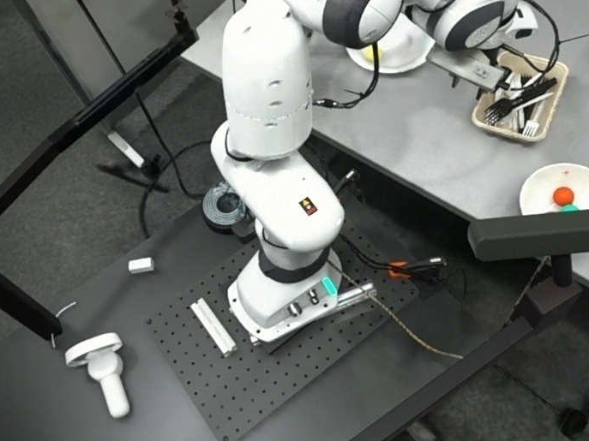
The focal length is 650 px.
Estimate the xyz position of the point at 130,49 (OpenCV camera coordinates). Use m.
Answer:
(-0.590, -0.618, 2.300)

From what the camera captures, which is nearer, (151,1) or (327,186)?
(327,186)

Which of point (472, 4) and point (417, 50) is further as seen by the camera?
point (417, 50)

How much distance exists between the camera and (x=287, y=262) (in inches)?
42.54

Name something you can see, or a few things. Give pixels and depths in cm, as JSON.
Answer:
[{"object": "white hand controller", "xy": [107, 370], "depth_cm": 121.7}]

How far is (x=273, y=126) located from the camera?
30.85 inches

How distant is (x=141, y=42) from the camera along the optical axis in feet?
7.631

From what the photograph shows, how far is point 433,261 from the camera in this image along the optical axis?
4.007 ft

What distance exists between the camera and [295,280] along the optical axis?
1.121 m

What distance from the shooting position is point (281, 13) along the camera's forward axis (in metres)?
0.708

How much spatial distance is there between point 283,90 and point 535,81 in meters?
0.552

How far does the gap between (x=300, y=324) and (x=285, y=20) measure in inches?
24.96

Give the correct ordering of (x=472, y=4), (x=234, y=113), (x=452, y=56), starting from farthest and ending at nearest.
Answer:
(x=452, y=56)
(x=472, y=4)
(x=234, y=113)

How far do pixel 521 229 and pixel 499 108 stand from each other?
0.826m

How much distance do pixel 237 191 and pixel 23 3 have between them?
1.266 m

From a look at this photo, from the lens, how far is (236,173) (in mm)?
930

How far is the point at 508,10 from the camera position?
104.7cm

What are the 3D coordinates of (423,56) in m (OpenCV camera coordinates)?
(0.302, -0.382, 1.498)
